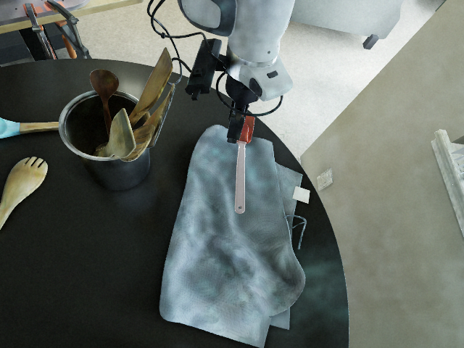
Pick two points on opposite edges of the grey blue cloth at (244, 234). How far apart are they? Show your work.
Physical size ≈ 43.4 cm
Endpoints: (219, 335), (268, 140)
Apparent size = √((268 - 219)² + (335 - 140)²) = 201 px
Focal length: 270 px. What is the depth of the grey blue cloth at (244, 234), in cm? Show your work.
Distance = focal length × physical size / apparent size = 270 × 43.4 / 201 = 58.3 cm
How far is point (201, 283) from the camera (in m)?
0.532
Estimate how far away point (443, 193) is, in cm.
70.0
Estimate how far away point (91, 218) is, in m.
0.546
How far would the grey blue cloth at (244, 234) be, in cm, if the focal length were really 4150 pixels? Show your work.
Distance = focal length × physical size / apparent size = 4150 × 43.4 / 201 = 896.1 cm
